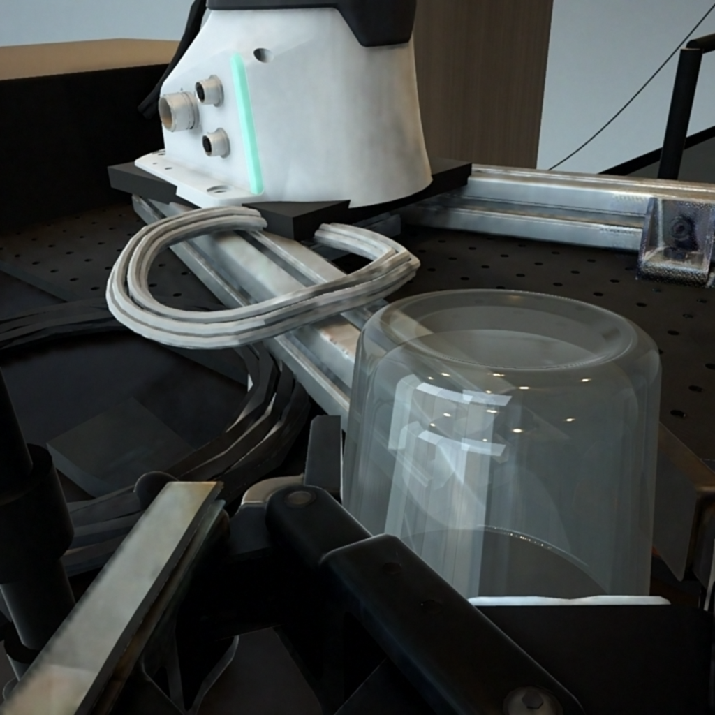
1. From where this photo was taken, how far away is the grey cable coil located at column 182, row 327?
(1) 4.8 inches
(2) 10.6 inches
2
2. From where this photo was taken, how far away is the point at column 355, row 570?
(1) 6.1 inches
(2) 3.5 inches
2
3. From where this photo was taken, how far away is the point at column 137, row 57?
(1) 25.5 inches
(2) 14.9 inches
1
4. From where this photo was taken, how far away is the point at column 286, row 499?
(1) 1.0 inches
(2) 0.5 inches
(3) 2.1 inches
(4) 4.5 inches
4
